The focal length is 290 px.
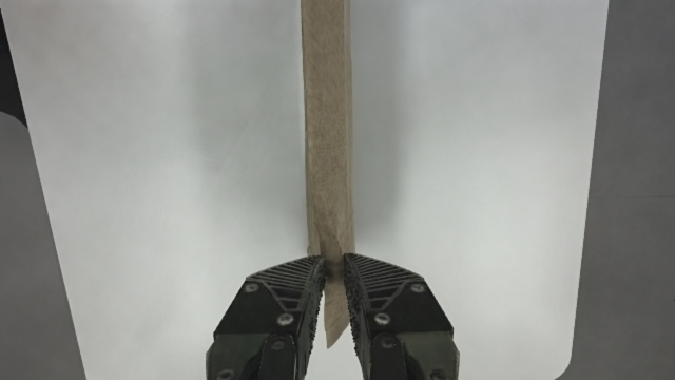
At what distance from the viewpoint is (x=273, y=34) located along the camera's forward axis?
295mm

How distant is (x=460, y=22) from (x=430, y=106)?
0.09 meters

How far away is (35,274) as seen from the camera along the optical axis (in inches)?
44.28

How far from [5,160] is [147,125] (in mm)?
1235

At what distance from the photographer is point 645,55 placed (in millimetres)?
1088

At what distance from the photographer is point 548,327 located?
14.39 inches

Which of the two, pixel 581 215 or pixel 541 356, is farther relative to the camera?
pixel 541 356

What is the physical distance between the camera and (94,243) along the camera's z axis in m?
0.33

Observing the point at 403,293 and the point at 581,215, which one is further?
the point at 581,215

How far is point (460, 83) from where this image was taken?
1.016 ft

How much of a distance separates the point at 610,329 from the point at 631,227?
1.536ft

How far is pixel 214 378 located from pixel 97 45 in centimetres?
35.9

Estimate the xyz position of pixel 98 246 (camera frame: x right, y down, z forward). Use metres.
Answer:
(-0.266, 0.063, 0.327)

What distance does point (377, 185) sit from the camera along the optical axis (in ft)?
1.07

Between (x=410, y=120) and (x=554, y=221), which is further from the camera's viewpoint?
(x=554, y=221)

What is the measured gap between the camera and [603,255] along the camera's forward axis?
1.23 meters

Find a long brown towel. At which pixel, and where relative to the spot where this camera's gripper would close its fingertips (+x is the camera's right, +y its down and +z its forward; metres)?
[328,181], offset (-0.004, -0.046, 0.015)

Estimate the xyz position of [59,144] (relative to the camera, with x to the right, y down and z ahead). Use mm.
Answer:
(-290, -48, 306)
